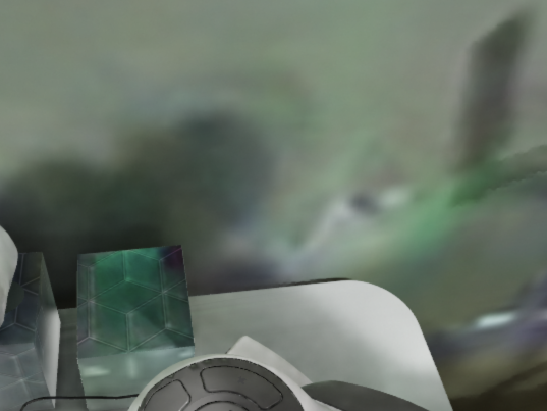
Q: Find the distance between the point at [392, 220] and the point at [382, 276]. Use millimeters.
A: 114 mm
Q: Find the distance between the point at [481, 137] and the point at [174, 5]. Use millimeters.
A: 373 mm
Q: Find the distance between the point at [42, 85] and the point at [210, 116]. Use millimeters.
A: 158 mm
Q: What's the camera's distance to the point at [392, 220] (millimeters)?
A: 840 mm
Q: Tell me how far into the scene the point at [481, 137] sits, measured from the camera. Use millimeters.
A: 763 mm
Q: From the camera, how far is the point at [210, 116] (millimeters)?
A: 664 mm
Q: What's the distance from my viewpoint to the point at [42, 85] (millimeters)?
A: 599 mm
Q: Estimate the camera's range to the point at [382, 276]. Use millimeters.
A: 925 mm
